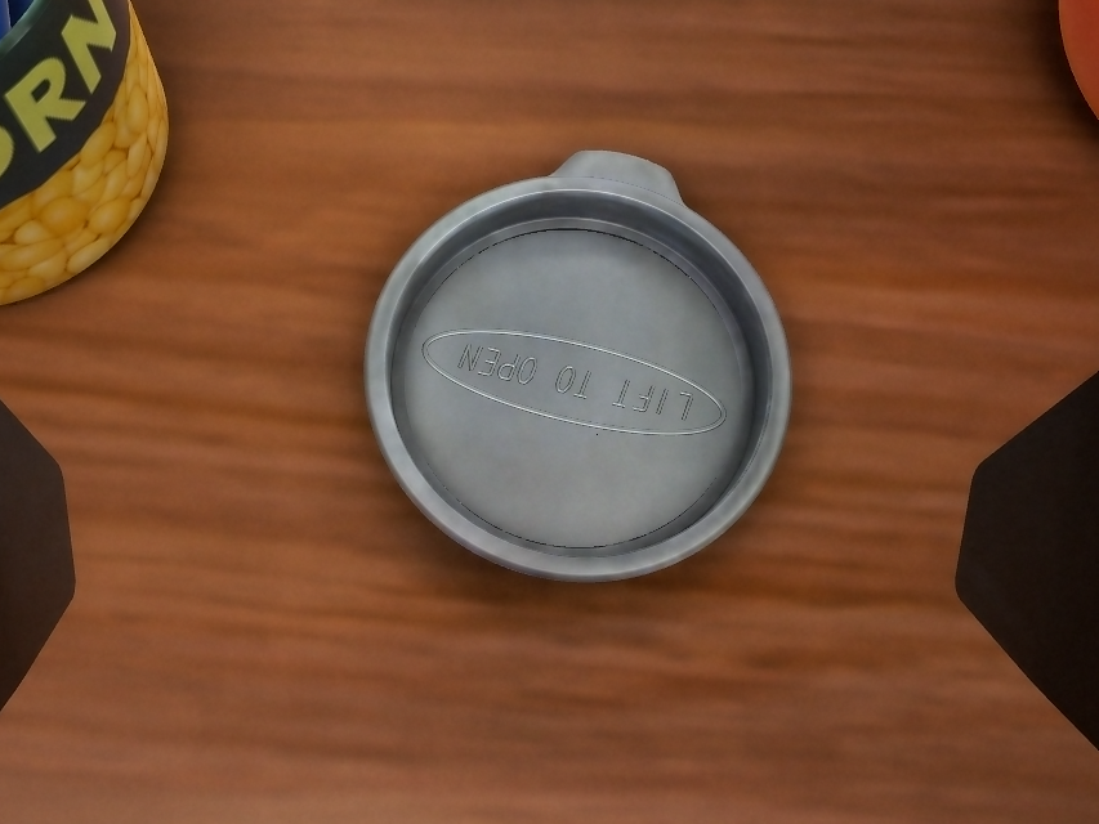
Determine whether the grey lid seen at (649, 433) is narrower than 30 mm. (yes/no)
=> No
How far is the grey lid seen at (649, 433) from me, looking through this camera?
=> Looks like 182 mm.
